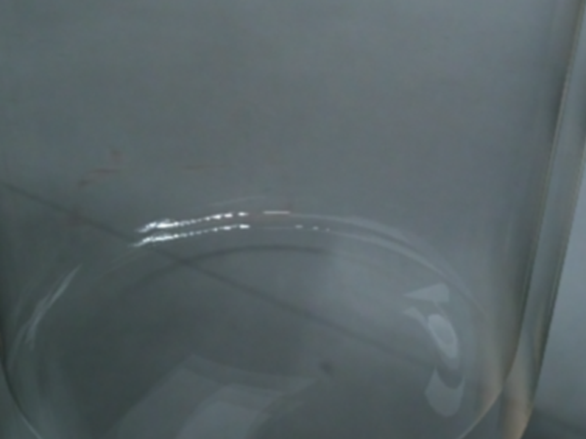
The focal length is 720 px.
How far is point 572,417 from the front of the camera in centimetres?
9.3

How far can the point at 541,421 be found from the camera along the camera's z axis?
0.305 feet

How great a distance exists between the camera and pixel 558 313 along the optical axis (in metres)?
0.11

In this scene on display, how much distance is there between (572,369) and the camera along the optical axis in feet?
0.33

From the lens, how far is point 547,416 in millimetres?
94

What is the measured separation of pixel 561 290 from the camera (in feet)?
0.39

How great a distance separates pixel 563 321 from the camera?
0.11 m

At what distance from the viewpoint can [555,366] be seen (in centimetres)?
10.2
